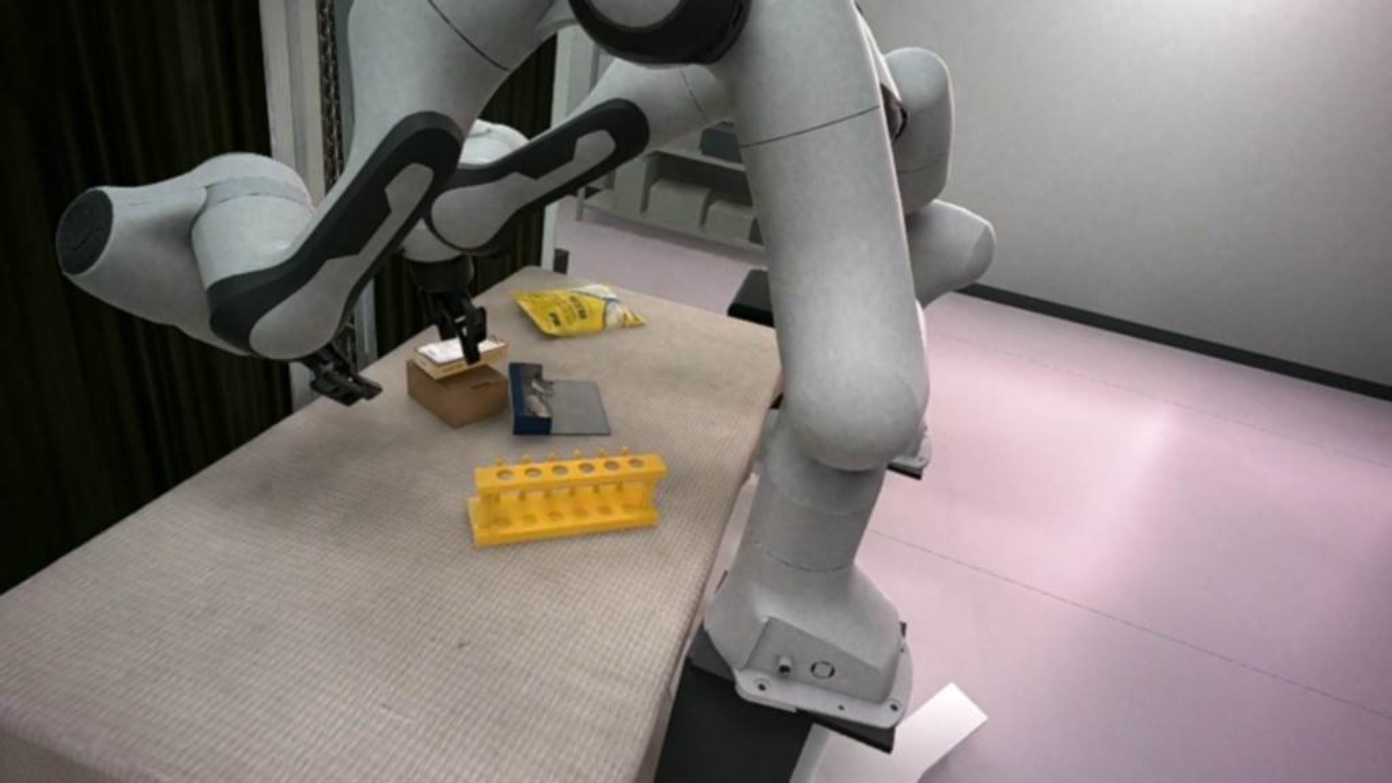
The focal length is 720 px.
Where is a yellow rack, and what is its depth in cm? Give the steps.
Pixel: (510, 509)
Endpoints: (467, 504), (655, 480)
Size in the image = √((655 - 467)² + (504 - 480)²) = 190 px
Physical size ≈ 22.1 cm
Distance = focal length · physical size / size in the image = 720 · 22.1 / 190 = 83.7 cm
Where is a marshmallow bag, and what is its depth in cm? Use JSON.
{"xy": [568, 317], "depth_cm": 129.9}
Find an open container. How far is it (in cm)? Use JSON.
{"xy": [570, 401], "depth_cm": 109.9}
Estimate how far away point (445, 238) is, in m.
0.75
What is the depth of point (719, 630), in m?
0.73
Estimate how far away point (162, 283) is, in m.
0.58
